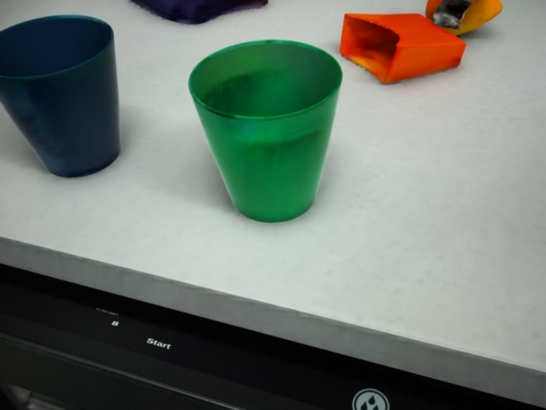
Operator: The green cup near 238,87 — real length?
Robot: roughly 99 mm
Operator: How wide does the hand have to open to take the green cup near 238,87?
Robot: roughly 69 mm
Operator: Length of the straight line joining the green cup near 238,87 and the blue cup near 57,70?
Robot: roughly 134 mm
